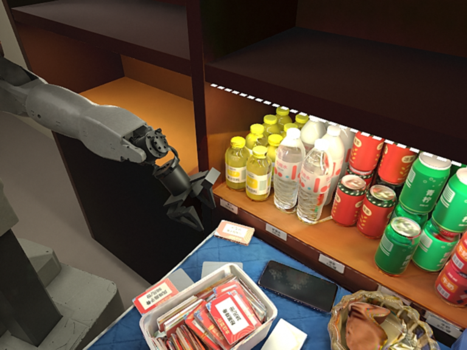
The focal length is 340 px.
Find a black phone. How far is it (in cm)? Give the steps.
Position in the image: (301, 282)
Opposite edges: (263, 272), (335, 301)
Size in the image = √((335 − 263)² + (301 − 272)²) = 78 px
True size ≈ 16.4 cm
Distance from the camera = focal length × true size / size in the image = 340 × 16.4 / 78 = 71.5 cm
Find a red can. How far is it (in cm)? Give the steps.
Position in the image: (376, 223)
Opposite edges: (366, 235), (385, 186)
Size in the image = √((385 − 366)² + (235 − 186)²) = 53 px
True size ≈ 12.6 cm
Distance from the camera = focal length × true size / size in the image = 340 × 12.6 / 53 = 80.8 cm
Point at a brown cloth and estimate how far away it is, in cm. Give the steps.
Position in the image: (362, 335)
Opposite edges: (346, 325), (382, 328)
Size in the image = √((382 − 346)² + (328 − 325)²) = 36 px
True size ≈ 6.8 cm
Distance from the camera = focal length × true size / size in the image = 340 × 6.8 / 36 = 64.2 cm
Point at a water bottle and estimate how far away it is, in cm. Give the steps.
Position in the image: (314, 178)
Opposite edges: (299, 181), (329, 187)
Size in the image = √((329 − 299)² + (187 − 181)²) = 31 px
True size ≈ 7.0 cm
Distance from the camera = focal length × true size / size in the image = 340 × 7.0 / 31 = 76.8 cm
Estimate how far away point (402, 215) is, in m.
0.71
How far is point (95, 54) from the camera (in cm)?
144.6
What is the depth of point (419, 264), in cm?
72.2
